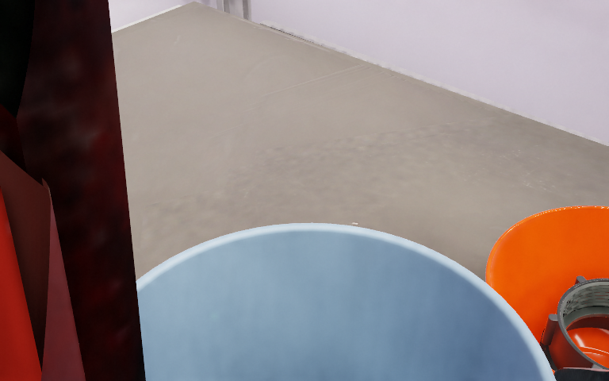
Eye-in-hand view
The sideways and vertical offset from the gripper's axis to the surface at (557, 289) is 12 cm right and 10 cm down.
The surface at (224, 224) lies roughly 27 cm from the fingertips.
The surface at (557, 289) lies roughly 22 cm from the fingertips.
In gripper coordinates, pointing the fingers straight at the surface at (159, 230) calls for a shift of 8 cm left and 11 cm down.
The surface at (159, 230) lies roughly 27 cm from the fingertips.
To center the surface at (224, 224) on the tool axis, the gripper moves 5 cm left and 11 cm down.
